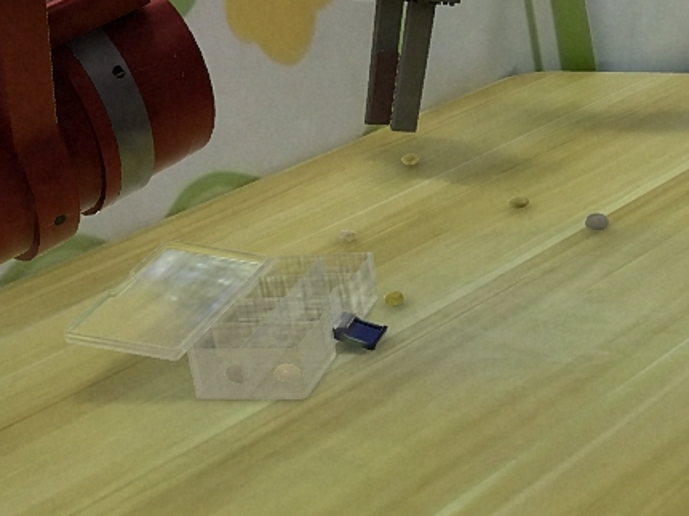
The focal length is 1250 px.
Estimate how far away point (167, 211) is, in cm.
97.4
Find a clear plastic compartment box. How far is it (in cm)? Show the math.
Position in the image: (237, 313)
Edge pixels: (81, 312), (384, 332)
Size in the image = sqrt((384 - 81)^2 + (332 - 312)^2) = 304 px
Physical size: about 16.7 cm
Depth = focal length * physical size / size in the image = 1250 * 16.7 / 304 = 68.7 cm
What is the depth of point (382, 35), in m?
0.944
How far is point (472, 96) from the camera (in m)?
1.167
